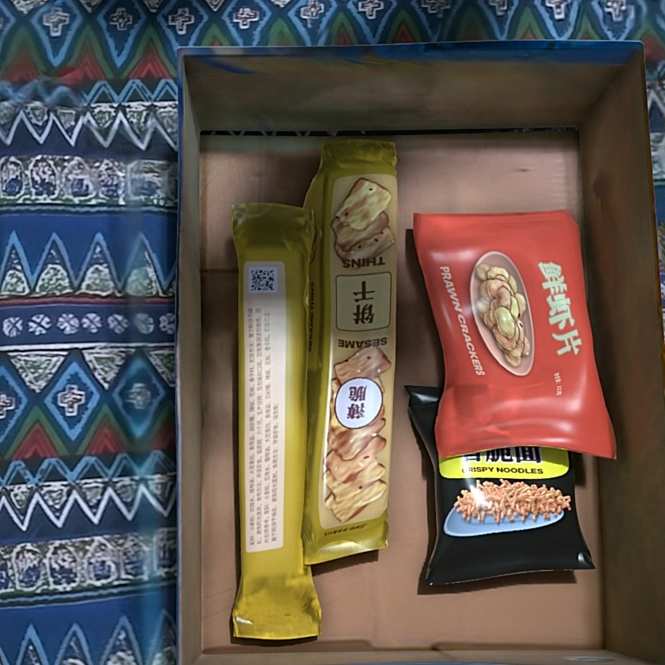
sensor-to-red snack bag at (522, 262) distance - 65.8 centimetres
the long gold snack packet at (277, 268) depth value - 64.0 centimetres
the spot at (579, 311) camera range - 64.6 centimetres
the spot at (620, 504) distance from viewpoint - 63.9 centimetres
